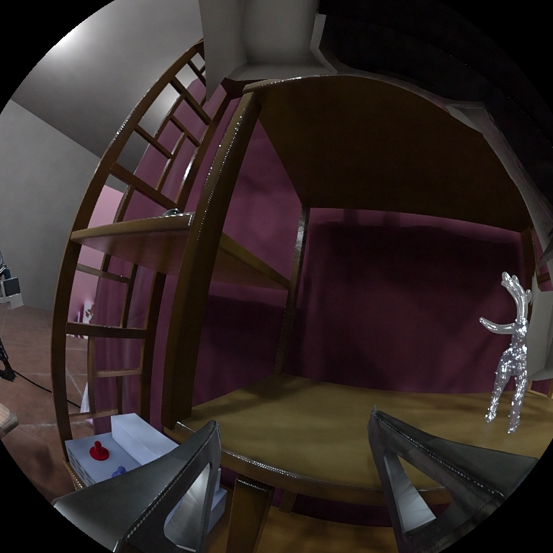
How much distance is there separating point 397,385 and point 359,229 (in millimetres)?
283

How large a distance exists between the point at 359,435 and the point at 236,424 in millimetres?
97

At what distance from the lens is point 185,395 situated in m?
0.126

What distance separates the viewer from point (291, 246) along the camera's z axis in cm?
42.5

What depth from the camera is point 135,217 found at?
25.69 inches

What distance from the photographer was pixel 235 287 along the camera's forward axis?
0.447 metres

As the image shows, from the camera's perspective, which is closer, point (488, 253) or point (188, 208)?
point (488, 253)

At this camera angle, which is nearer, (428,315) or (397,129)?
(397,129)

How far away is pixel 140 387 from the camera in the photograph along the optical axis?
40.0cm

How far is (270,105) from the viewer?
177 millimetres

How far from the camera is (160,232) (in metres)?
0.151

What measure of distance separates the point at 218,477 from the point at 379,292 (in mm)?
414

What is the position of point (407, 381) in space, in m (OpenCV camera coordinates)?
(0.216, 0.174, 0.290)

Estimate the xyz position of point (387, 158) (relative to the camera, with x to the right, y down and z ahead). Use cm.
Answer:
(13.3, -14.3, 21.7)

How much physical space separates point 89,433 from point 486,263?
5.014ft

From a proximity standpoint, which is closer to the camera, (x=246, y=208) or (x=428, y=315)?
(x=428, y=315)

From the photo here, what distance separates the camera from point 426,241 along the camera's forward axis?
324 millimetres
